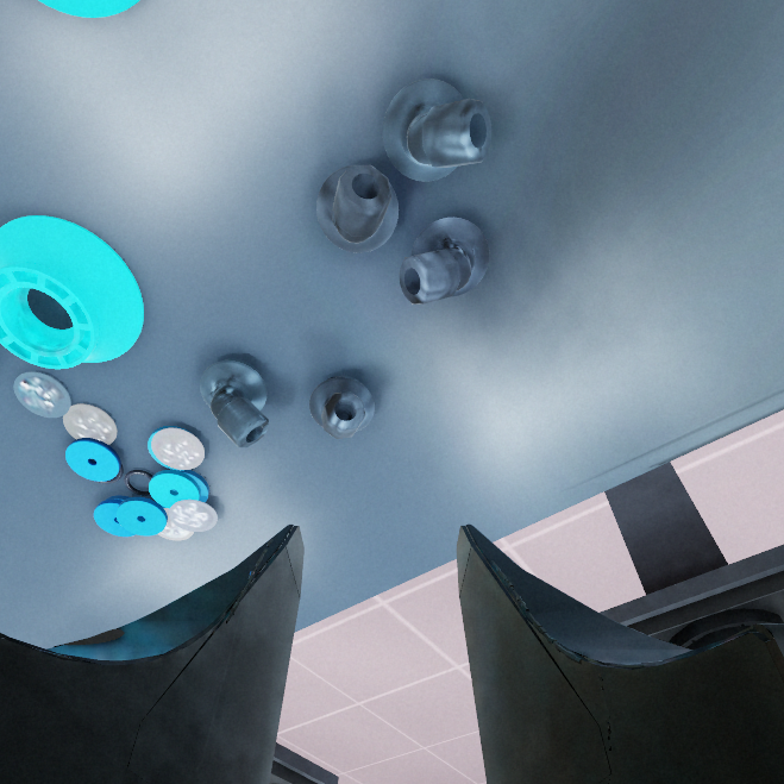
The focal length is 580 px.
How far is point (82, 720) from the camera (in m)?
0.050
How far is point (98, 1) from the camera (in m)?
0.176
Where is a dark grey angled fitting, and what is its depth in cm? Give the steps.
Location: (237, 390)
Endpoints: (219, 361), (259, 441)
Span in the image = sqrt((259 - 219)^2 + (441 - 361)^2) = 89 px
True span ≈ 3.9 cm
Depth = focal length * true span / span in the image = 580 * 3.9 / 89 = 25.4 cm
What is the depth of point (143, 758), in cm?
6.2
